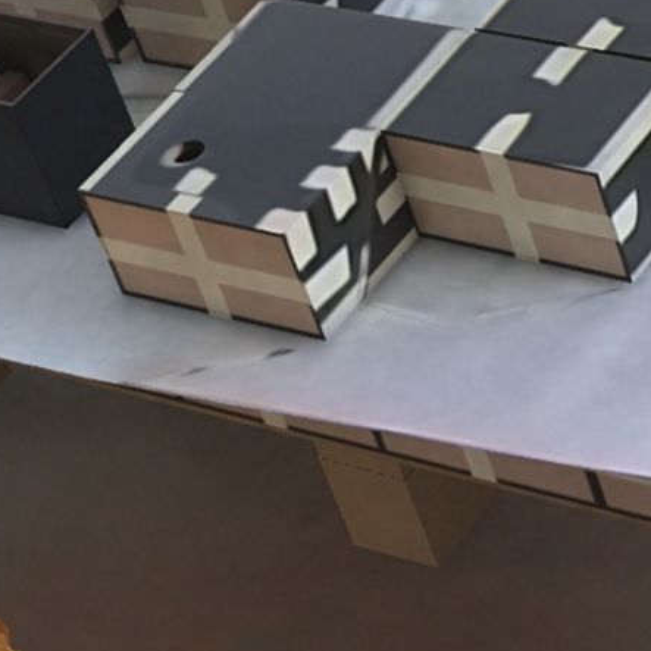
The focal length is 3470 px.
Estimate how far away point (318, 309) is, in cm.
271.2
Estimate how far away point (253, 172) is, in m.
2.732
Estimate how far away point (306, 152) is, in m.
2.737
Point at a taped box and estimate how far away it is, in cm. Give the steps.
Pixel: (572, 184)
Edge pixels: (522, 260), (561, 46)
Size in pixels = √((561 − 522)² + (260 − 46)²) = 218 px
Physical size ≈ 17.3 cm
Distance from the camera = focal length × physical size ÷ size in pixels = 3470 × 17.3 ÷ 218 = 275.4 cm
